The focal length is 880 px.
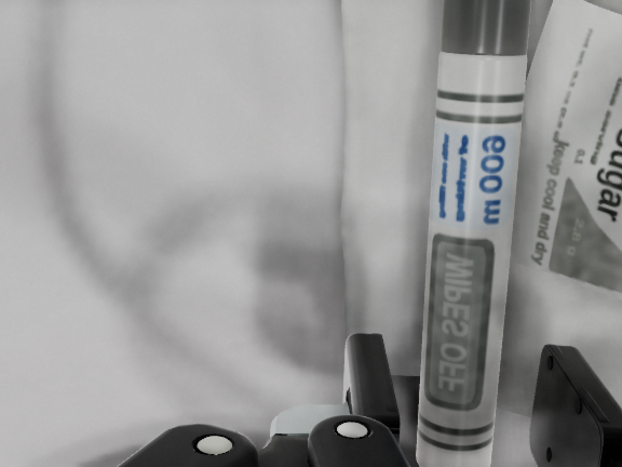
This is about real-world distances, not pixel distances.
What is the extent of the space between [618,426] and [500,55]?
0.210 feet

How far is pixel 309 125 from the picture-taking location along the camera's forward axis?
170mm

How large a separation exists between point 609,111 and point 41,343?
4.76 inches

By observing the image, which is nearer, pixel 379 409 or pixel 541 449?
pixel 379 409

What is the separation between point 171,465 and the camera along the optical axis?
109 millimetres

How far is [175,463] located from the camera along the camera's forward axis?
4.30 inches

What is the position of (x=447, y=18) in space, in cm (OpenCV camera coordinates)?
(2.4, -3.7, 15.3)

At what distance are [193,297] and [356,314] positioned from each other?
0.033m

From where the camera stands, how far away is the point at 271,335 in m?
0.181

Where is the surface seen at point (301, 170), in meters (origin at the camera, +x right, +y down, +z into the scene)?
(-0.002, -0.012, 0.172)

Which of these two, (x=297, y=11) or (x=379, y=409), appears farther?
(x=297, y=11)

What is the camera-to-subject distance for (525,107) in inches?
6.45

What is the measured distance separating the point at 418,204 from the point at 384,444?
0.066 m

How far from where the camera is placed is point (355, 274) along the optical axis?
0.568 feet

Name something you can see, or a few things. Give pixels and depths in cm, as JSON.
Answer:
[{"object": "pen", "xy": [475, 224], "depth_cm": 15.8}]

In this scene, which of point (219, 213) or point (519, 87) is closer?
point (519, 87)

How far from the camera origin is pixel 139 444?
7.41 inches

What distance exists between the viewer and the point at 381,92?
16.5cm
